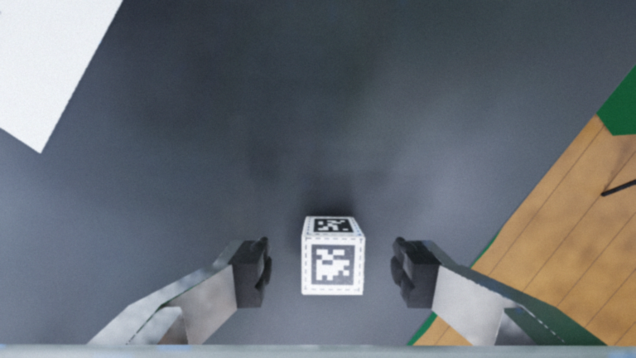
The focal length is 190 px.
I'm about to grab the white marker cube at 332,251. How wide is it? Round it.
1 inch, roughly.
